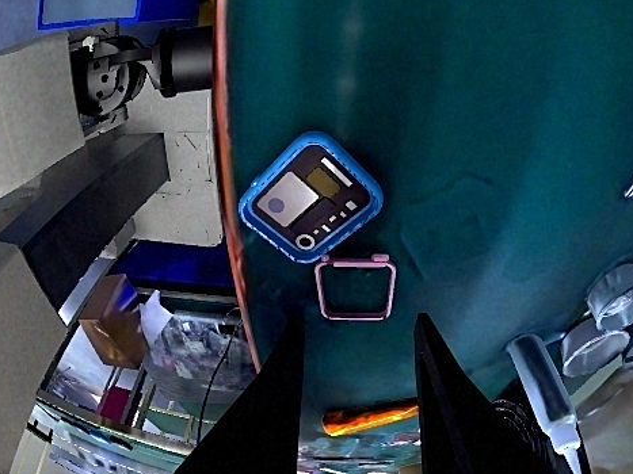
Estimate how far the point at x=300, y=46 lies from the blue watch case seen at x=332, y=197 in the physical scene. ~5.4 centimetres
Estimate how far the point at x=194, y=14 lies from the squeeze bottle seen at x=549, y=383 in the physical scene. ~98.5 centimetres
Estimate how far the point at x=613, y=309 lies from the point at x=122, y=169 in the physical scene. ~68.6 centimetres
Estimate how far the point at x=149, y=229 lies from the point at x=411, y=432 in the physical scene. ~79.9 centimetres
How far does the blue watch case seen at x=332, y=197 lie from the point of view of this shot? About 11.2 centimetres.
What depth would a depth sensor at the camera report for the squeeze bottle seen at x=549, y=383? The camera is 12.6 centimetres from the squeeze bottle seen at x=549, y=383.
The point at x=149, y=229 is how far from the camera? 79.2 centimetres or so.
